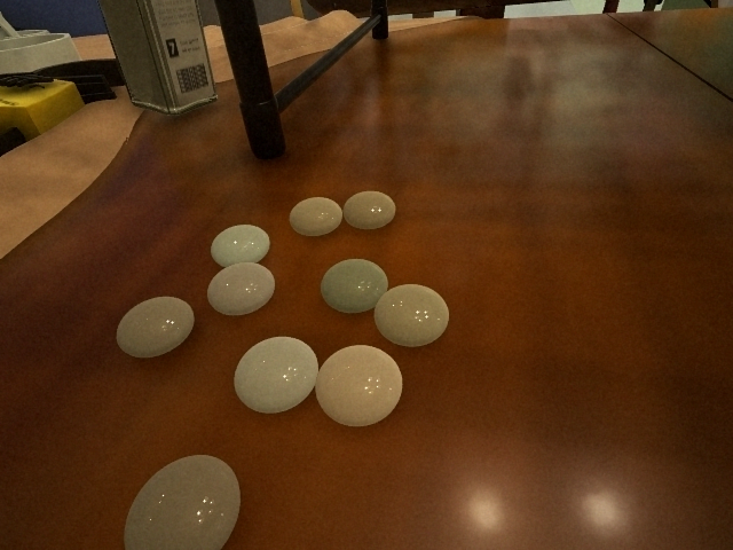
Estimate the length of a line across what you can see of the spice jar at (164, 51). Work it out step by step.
Real size ~ 5.4 cm
Edge pixels: (116, 62), (206, 43)
Size in pixels = sqrt((206 - 116)**2 + (62 - 43)**2) = 92 px
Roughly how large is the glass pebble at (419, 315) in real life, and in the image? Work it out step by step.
Real size ~ 1.8 cm
Edge pixels: (374, 315), (448, 315)
Size in pixels = 448 - 374 = 74 px
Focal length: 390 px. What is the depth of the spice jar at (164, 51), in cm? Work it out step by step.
Distance = focal length * real size / size in pixels = 390 * 5.4 / 92 = 22.9 cm
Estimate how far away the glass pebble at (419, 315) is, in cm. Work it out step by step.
Distance = focal length * real size / size in pixels = 390 * 1.8 / 74 = 9.5 cm
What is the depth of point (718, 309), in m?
0.10
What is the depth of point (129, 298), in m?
0.12
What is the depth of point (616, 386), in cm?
8.3
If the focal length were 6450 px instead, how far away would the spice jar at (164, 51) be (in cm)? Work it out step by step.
Distance = focal length * real size / size in pixels = 6450 * 5.4 / 92 = 378.6 cm
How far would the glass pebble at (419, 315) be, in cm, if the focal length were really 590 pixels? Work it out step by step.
Distance = focal length * real size / size in pixels = 590 * 1.8 / 74 = 14.4 cm
